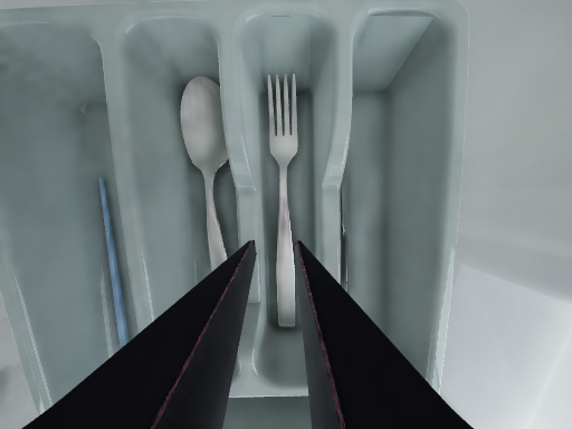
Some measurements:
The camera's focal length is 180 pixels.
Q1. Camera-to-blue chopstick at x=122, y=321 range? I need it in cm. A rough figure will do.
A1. 16

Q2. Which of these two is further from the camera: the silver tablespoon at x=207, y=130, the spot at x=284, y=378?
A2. silver tablespoon at x=207, y=130

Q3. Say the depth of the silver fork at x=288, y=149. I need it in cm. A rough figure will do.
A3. 15

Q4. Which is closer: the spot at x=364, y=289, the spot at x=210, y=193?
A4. spot at x=210, y=193

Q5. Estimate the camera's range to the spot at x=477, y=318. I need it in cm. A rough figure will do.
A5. 17

